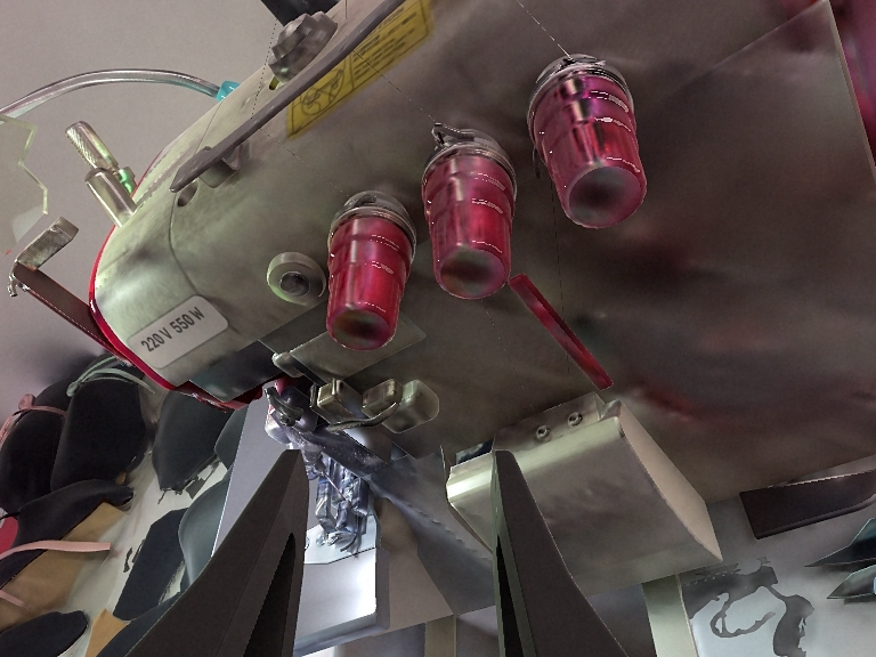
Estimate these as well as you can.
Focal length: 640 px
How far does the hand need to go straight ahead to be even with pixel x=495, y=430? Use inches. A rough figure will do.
Roughly 3 in ahead of the tips.
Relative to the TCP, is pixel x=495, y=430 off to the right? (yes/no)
Yes
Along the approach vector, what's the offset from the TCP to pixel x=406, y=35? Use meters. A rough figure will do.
Roughly 0.11 m.
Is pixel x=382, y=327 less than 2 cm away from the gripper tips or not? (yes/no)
No
